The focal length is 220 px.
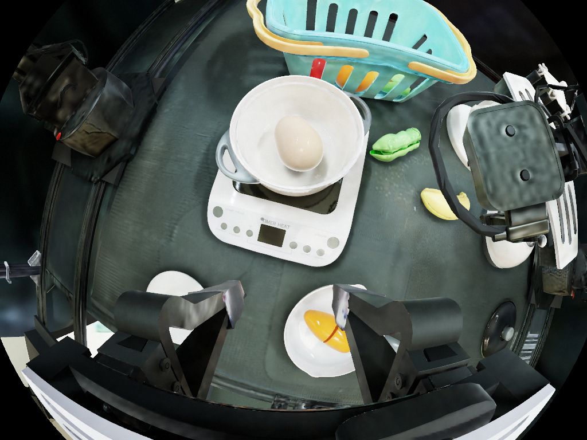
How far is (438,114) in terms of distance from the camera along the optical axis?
0.262 ft

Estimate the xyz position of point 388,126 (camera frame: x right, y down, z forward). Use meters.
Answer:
(0.136, -0.133, 0.271)

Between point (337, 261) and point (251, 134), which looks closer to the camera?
point (251, 134)

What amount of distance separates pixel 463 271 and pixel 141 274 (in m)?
0.465

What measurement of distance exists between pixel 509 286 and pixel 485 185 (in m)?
0.397

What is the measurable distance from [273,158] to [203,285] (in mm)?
171

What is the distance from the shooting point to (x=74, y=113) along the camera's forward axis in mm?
162

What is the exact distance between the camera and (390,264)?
0.252 meters

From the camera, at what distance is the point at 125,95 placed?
0.719 ft

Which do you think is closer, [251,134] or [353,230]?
[251,134]

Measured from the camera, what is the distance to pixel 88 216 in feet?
0.750

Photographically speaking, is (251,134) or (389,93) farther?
(389,93)

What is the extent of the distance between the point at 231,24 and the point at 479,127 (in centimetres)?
45.2

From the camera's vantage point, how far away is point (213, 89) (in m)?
0.271

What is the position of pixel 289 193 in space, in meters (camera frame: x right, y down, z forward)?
(-0.004, -0.024, 0.195)

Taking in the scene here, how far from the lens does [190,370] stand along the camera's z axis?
0.073m

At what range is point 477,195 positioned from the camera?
83mm
